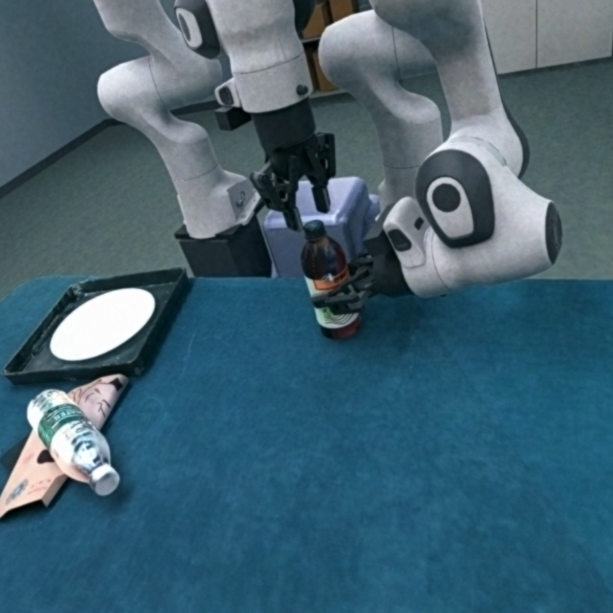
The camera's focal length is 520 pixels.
The white plate near (x=114, y=322) — depth? In centimeters, please.
=> It's about 101.3 centimetres away.
Not the pixel distance, the real one: how far is the white plate near (x=114, y=322) from the water bottle near (x=73, y=438)? In centimeters, please.
=> I get 35.7 centimetres.
i need the depth for the spot at (x=476, y=316)
In centimeters, please.
=> Maybe 78.6 centimetres.
What's the distance from my viewpoint to the water bottle near (x=73, y=438)? In centimeters, please.
=> Roughly 69.2 centimetres.
Is the dark brown drink bottle near (x=322, y=260) at a shallower depth than the spot at (x=205, y=334)? (Y/N)
=> Y
Straight-line distance, the spot at (x=205, y=334) to the dark brown drink bottle near (x=322, y=260)? In centimeters, please.
=> 29.3 centimetres
What depth does the camera see the spot at (x=59, y=433) at? In centimeters, please.
=> I'd say 70.9 centimetres.
depth from camera for the spot at (x=474, y=462)
In centimeters, please.
=> I'd estimate 60.1 centimetres.
